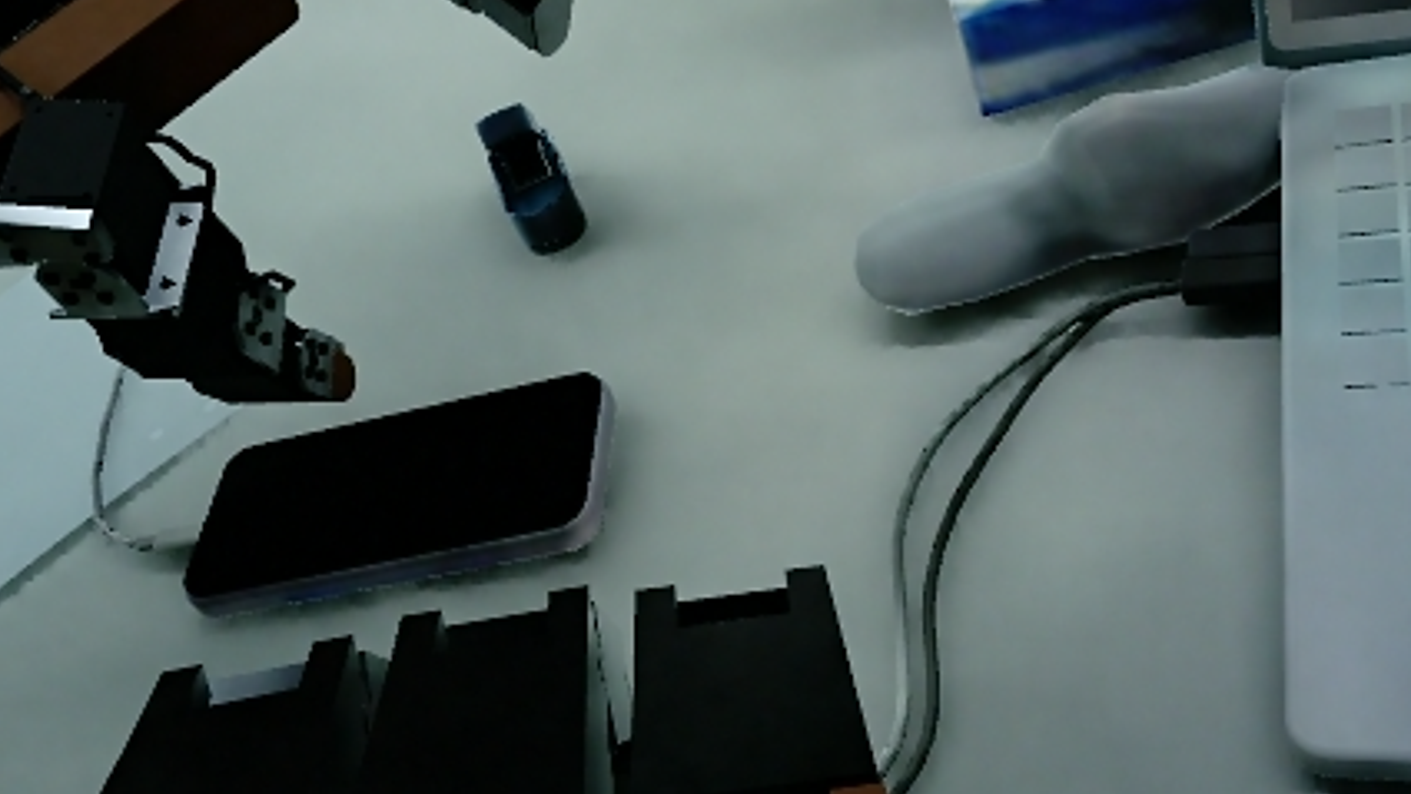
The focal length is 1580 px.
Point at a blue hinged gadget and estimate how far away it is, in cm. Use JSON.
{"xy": [526, 197], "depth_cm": 65.6}
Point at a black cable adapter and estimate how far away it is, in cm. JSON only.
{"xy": [1223, 270], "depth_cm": 47.9}
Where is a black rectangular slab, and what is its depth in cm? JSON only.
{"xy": [297, 519], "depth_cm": 54.9}
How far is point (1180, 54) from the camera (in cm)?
58.9
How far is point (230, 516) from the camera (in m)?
0.56
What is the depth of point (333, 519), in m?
0.54
